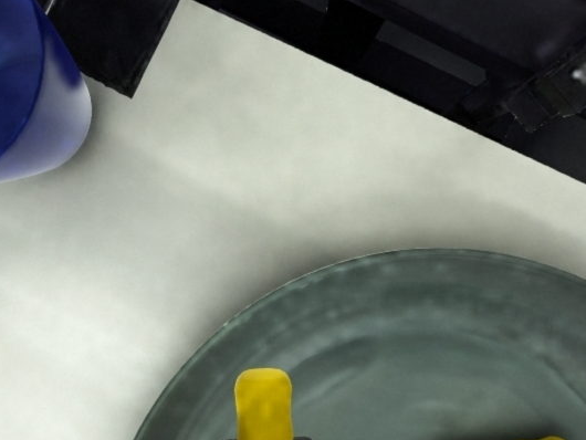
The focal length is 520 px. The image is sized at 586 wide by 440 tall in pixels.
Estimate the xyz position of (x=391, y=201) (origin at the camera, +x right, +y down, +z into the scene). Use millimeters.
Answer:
(42, -8, 227)

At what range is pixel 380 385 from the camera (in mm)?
220

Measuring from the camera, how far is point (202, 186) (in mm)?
223

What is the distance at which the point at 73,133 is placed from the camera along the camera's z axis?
190 mm

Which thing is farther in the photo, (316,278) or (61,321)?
(61,321)

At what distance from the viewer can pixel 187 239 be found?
222 mm

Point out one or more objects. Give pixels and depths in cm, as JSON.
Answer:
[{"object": "yellow stick", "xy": [272, 406], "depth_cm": 11.2}]

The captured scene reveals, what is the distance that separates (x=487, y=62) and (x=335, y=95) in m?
0.072

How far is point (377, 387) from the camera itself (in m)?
0.220

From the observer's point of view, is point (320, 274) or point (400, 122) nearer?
point (320, 274)

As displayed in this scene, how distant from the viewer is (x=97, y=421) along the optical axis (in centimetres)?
22.1

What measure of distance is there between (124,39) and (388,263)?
0.146m

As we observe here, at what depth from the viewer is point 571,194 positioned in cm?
23.0

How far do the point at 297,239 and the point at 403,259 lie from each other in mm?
50

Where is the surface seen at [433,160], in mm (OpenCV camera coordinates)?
(60, -26, 227)

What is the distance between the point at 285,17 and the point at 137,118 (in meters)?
0.727

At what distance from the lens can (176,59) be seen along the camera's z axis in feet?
0.728

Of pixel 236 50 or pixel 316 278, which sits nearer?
pixel 316 278
